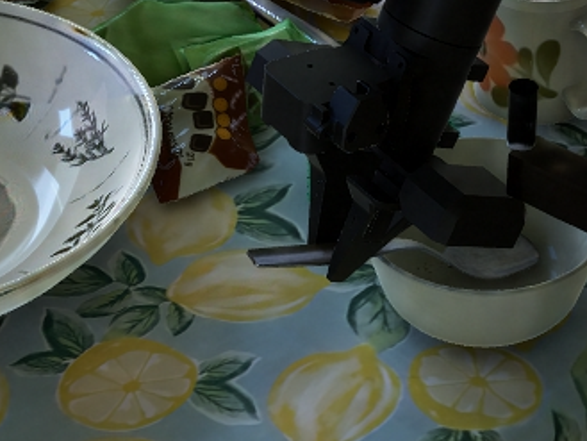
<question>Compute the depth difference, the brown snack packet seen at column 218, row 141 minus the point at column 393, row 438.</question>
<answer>0.2m</answer>
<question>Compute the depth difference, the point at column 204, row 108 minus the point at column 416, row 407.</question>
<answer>0.2m</answer>
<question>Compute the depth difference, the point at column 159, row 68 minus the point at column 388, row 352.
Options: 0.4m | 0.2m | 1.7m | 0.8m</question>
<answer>0.2m</answer>
